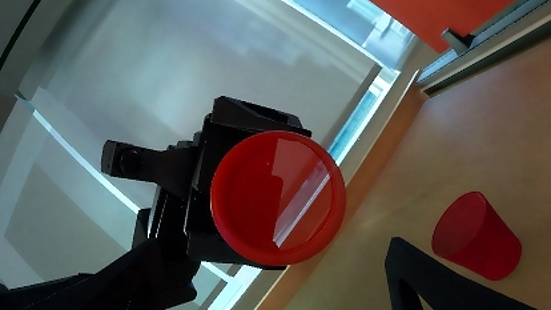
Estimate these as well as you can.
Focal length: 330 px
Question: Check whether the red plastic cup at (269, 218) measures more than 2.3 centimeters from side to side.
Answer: yes

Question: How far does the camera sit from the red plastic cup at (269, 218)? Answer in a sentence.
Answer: The range from the camera to the red plastic cup at (269, 218) is 12.6 centimeters.

